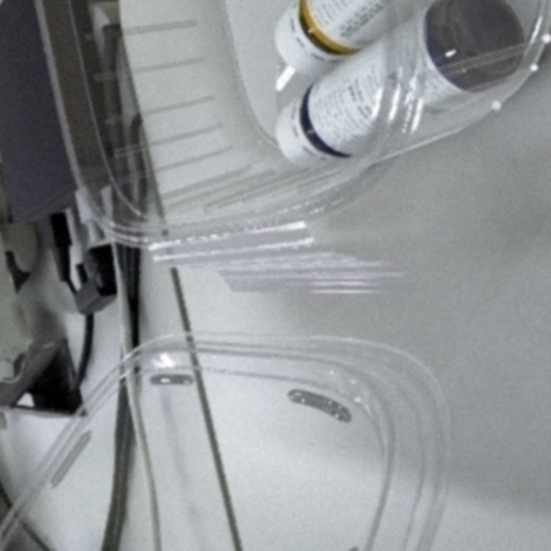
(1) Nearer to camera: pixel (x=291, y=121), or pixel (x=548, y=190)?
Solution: Pixel (x=548, y=190)
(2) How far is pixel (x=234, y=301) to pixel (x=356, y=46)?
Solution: 14.7 cm
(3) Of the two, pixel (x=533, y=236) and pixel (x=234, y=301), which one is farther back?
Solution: Pixel (x=234, y=301)
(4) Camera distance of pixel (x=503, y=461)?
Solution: 24.8 cm
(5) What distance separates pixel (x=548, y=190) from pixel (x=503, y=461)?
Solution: 7.7 cm
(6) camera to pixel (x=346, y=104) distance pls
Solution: 22.7 cm
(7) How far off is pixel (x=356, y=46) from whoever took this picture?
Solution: 23.4 cm
